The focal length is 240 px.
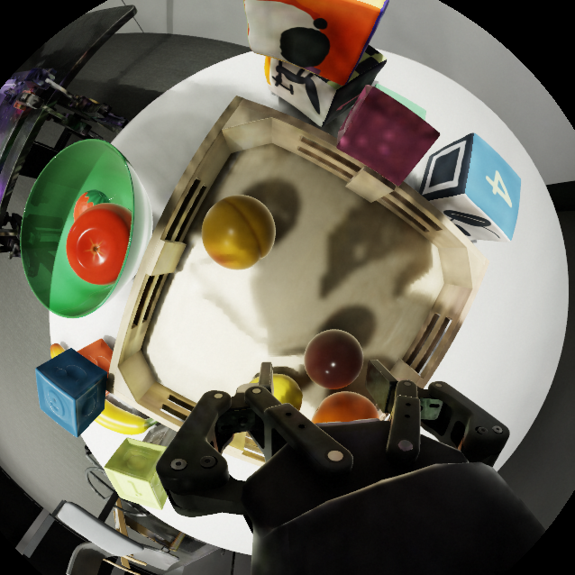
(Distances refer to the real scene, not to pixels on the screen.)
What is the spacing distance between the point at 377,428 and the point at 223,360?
0.183 meters

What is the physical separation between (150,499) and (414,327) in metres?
0.336

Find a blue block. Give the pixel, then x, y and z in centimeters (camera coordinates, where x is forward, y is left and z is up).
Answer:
(62, 398), at (12.4, 19.0, -8.9)

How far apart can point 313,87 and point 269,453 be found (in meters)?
0.252

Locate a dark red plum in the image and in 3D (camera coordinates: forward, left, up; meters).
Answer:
(335, 349), at (0.190, -0.040, -0.050)

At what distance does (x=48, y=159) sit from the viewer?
23.8 cm

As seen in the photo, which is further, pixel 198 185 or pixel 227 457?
pixel 227 457

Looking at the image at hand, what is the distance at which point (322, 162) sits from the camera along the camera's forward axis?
0.206 metres

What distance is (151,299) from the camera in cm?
21.1

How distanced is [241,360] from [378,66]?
1.025ft

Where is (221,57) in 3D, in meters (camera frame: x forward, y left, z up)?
(0.803, 0.302, 1.182)

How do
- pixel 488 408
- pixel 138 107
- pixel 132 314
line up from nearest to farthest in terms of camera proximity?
pixel 132 314 → pixel 488 408 → pixel 138 107

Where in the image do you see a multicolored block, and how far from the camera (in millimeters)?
[335,51], 100 millimeters

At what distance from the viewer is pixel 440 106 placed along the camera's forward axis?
8.52 inches

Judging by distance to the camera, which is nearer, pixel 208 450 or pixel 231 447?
pixel 208 450

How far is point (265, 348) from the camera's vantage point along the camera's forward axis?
0.762ft

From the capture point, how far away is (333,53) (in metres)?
0.103

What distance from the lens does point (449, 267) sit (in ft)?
0.720

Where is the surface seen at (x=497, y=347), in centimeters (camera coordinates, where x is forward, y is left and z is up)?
(26.3, -32.0, -8.0)

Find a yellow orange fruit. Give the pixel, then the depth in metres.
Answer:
[240,233], 0.162 metres

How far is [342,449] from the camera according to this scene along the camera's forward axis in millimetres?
63
